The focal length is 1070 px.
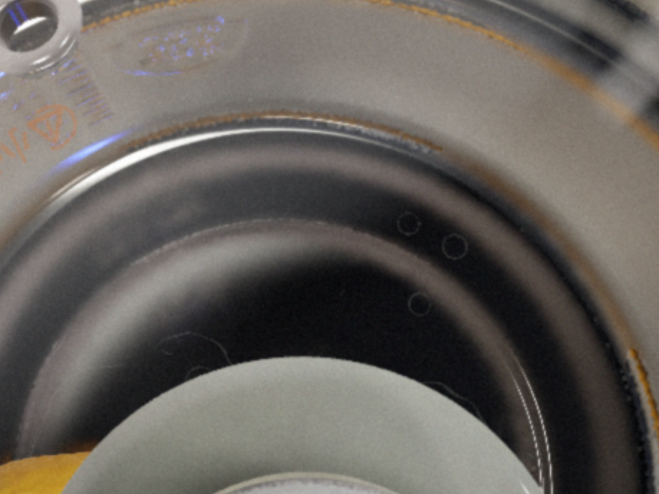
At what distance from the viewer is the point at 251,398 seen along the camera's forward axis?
0.131 m

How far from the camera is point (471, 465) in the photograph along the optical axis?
13.2 cm

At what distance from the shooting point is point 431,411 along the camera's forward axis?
0.133m

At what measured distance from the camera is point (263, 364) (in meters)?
0.133

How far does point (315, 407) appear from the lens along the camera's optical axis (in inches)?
5.17

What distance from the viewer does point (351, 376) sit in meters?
0.132

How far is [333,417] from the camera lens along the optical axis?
0.430 ft

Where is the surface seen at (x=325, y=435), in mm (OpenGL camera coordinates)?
(-1, -23, -130)

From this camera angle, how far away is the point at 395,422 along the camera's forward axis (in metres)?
0.132

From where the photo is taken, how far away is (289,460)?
0.425ft
